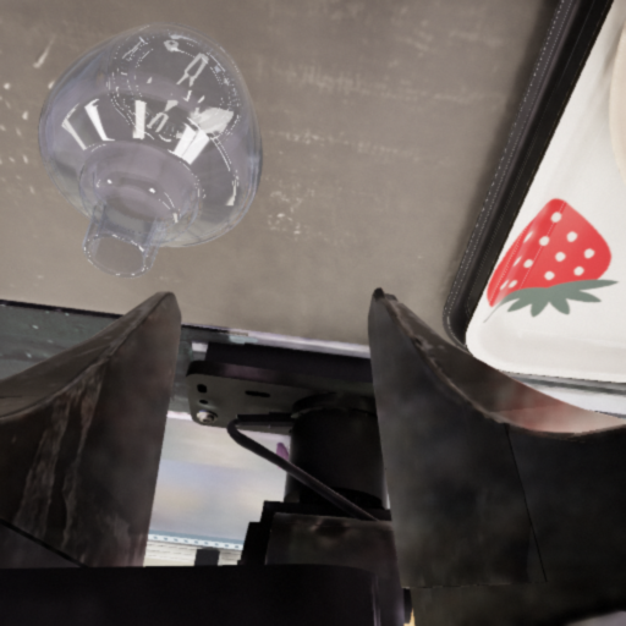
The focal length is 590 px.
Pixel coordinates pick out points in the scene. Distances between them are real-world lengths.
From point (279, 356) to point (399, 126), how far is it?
0.180 metres

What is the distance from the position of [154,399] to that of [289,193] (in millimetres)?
162

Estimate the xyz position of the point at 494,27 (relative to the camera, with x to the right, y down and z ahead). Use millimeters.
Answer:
(62, -98, 204)

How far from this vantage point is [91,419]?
3.69 inches

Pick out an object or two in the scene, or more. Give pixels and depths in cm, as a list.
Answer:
- clear container (141, 100): 17.5 cm

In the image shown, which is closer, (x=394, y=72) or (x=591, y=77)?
(x=591, y=77)

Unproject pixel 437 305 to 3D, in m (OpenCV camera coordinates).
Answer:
(0.069, -0.004, 0.332)

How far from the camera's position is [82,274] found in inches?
13.23

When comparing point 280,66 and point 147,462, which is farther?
point 280,66

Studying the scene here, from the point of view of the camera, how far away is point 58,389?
0.085 m

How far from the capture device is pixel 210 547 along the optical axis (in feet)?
2.550

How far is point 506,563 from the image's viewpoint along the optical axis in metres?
0.069

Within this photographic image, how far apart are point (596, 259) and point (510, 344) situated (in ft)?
0.235

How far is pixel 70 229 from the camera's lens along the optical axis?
12.05 inches

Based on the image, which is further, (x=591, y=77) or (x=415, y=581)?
(x=591, y=77)

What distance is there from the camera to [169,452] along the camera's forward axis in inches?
20.93

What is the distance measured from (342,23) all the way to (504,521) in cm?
18.7

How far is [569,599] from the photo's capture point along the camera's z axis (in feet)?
0.180
